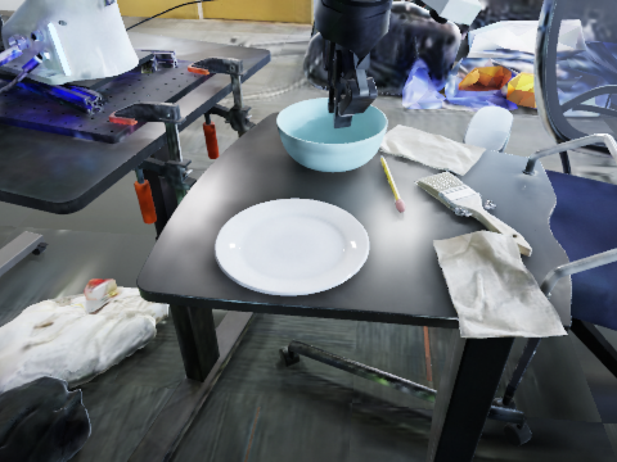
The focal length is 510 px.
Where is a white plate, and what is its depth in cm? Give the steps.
Position in the image: (309, 234)
Edge pixels: (214, 247), (368, 247)
Size in pixels = 368 - 214 = 154 px
Physical size ≈ 18.7 cm
Depth = focal length * physical size / size in pixels = 510 * 18.7 / 154 = 61.9 cm
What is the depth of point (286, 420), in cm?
122.7
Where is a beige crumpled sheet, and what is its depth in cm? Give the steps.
Position in the image: (485, 295)
Edge pixels: (452, 301), (534, 277)
Size in pixels = sqrt((534 - 452)^2 + (301 - 277)^2) = 85 px
Physical size ≈ 10.0 cm
Depth = focal length * physical size / size in pixels = 510 * 10.0 / 85 = 60.0 cm
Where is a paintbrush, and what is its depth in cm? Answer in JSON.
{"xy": [468, 204], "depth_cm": 70.5}
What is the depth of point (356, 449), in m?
1.171
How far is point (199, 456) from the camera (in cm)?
115.0
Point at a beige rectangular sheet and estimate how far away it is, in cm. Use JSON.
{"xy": [455, 158], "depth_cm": 82.7}
